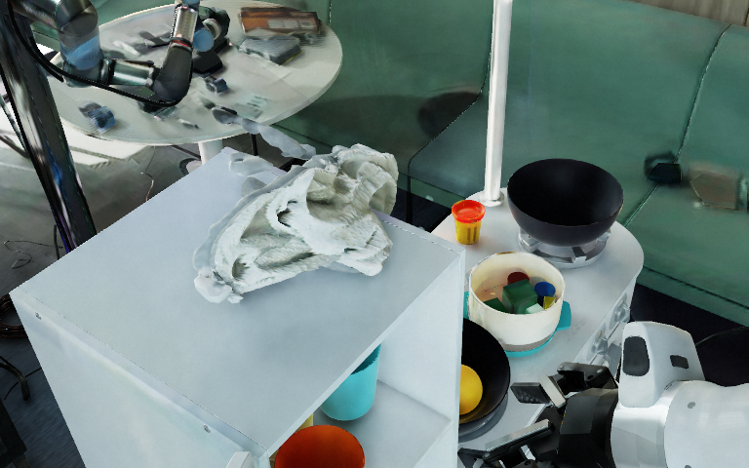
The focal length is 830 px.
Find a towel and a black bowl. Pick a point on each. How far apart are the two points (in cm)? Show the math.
Towel: at (321, 195), depth ≈ 67.2 cm
Black bowl: at (559, 204), depth ≈ 129.4 cm
Gap in the image plane ≈ 33.4 cm
Depth gap = 129.4 - 67.2 = 62.2 cm
Total distance = sqrt(gap in the image plane^2 + depth gap^2) = sqrt(33.4^2 + 62.2^2) = 70.6 cm
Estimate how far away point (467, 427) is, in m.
0.98
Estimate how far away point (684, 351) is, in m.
0.64
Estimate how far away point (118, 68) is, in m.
2.08
